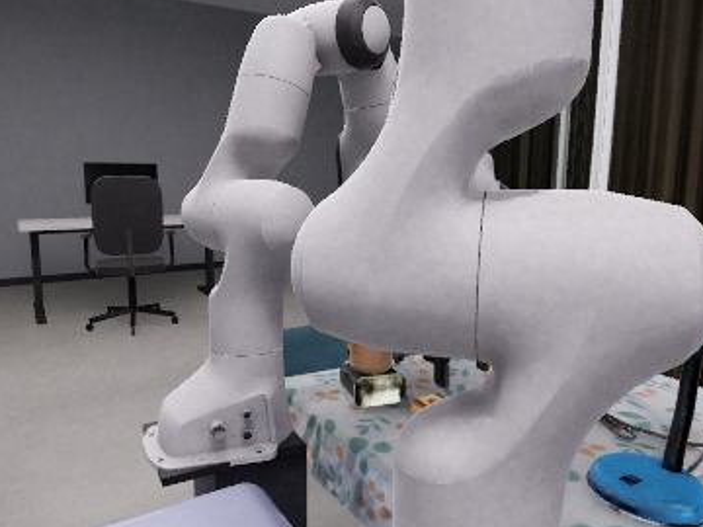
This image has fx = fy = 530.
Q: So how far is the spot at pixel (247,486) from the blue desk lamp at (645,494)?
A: Roughly 47.5 cm
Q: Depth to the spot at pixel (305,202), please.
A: Roughly 69.9 cm
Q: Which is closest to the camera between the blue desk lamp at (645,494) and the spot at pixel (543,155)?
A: The blue desk lamp at (645,494)
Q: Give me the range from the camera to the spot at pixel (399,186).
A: Roughly 30.1 cm
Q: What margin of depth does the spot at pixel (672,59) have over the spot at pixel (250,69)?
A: Roughly 37.9 cm
